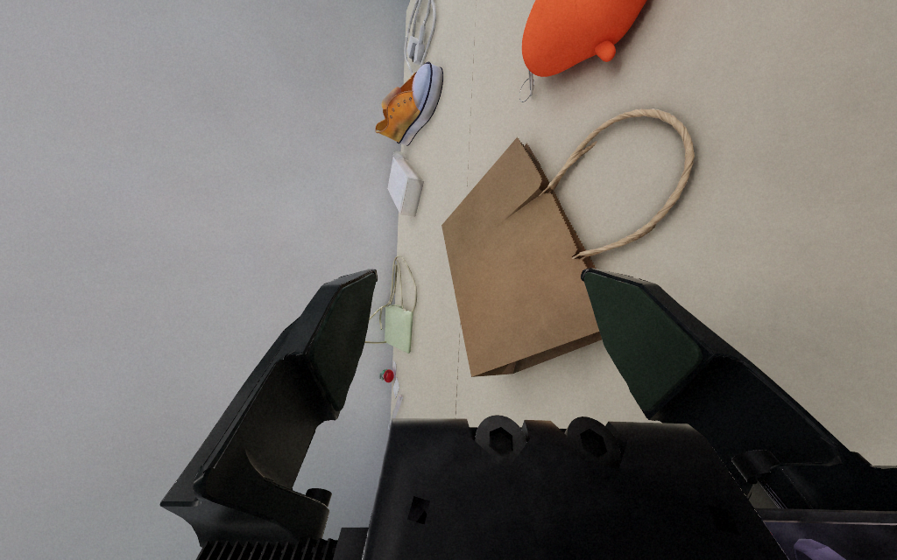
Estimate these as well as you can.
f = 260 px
How far does the arm still need to advance before the fingertips are even with the orange plush toy at (546, 49)? No need to be exact.
21 cm.
Can you confirm the brown paper bag at (499, 239) lies to the right of the end effector? True or false?
True.
Is the orange plush toy at (546, 49) located on the left relative to the gripper in this image? True or false?
False.
Which one's closer to my fingers, the point at (559, 308) or the point at (780, 250)?
The point at (559, 308).
